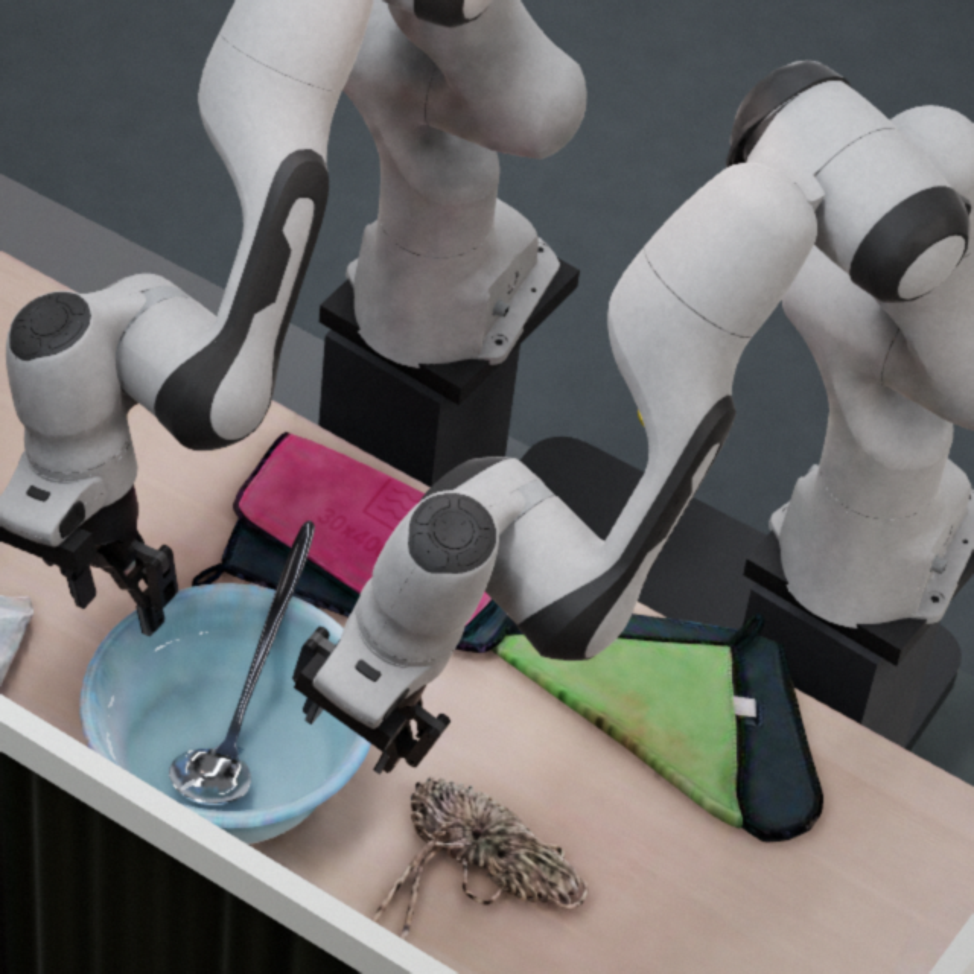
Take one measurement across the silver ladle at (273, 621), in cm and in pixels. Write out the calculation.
Actual size: about 15.2 cm
Opposite edges: (252, 681), (310, 520)
Size in pixels = sqrt((310 - 252)^2 + (681 - 520)^2) = 171 px
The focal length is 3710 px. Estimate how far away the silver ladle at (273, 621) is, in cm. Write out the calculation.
Distance = focal length * actual size / size in pixels = 3710 * 15.2 / 171 = 329.8 cm
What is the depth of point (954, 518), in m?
3.459
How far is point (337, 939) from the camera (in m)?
1.930
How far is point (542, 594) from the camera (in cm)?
294.0
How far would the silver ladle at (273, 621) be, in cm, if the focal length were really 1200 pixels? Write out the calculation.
Distance = focal length * actual size / size in pixels = 1200 * 15.2 / 171 = 106.7 cm
